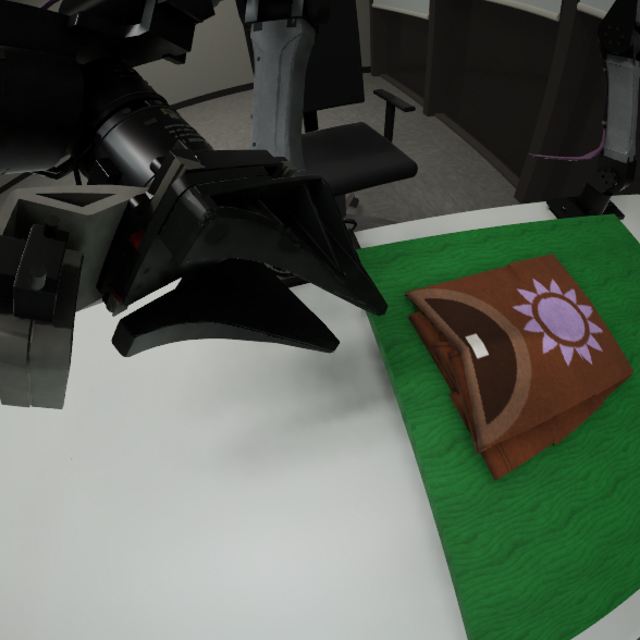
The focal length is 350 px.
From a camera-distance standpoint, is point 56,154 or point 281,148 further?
point 281,148

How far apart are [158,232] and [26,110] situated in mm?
79

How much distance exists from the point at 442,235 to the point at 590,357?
0.23 meters

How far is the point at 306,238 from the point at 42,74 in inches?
5.47

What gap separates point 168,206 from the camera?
90 mm

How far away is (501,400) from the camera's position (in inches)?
9.95

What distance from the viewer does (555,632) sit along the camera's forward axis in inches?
5.90

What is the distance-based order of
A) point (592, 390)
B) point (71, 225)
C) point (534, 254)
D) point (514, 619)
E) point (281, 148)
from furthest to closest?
point (534, 254), point (281, 148), point (592, 390), point (514, 619), point (71, 225)

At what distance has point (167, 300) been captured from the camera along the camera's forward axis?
14.2cm

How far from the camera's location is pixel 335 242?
17.8 cm

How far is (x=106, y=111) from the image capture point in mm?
116

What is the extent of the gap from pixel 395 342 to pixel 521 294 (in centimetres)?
14.6

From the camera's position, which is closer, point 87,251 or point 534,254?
point 87,251

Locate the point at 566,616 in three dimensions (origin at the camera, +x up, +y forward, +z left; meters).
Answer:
(-0.246, 0.156, -0.205)

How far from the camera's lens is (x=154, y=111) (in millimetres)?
124

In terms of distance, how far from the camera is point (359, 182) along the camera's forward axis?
1.09m

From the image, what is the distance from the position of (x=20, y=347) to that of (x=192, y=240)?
56 mm

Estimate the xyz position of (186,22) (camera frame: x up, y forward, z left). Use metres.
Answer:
(0.155, 0.123, 0.070)

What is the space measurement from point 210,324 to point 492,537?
26.0 cm

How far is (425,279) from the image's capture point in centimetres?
36.2

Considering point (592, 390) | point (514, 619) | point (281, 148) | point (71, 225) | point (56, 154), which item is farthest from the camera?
point (281, 148)

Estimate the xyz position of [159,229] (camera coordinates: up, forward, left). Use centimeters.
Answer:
(2.8, 9.4, 4.9)
